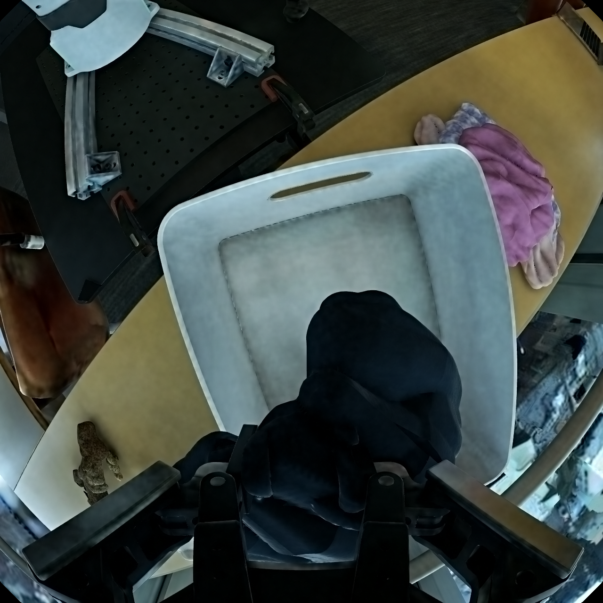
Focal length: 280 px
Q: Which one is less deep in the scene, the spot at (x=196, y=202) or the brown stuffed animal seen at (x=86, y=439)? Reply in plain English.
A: Between the brown stuffed animal seen at (x=86, y=439) and the spot at (x=196, y=202), the nearer to the camera turns out to be the spot at (x=196, y=202).
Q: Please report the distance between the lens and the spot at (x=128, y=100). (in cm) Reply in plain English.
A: The camera is separated from the spot at (x=128, y=100) by 30.3 cm.
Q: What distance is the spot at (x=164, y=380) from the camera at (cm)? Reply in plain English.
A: Measured from the camera, the spot at (x=164, y=380) is 37.6 cm away.
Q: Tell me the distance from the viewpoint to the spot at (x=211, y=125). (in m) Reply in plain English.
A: The estimated depth of the spot at (x=211, y=125) from the camera is 0.316 m.
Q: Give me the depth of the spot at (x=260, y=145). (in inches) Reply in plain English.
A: Measured from the camera, the spot at (x=260, y=145) is 13.2 in away.
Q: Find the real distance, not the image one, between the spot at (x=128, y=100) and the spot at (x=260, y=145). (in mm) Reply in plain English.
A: In the real scene, the spot at (x=128, y=100) and the spot at (x=260, y=145) are separated by 239 mm, point to point.
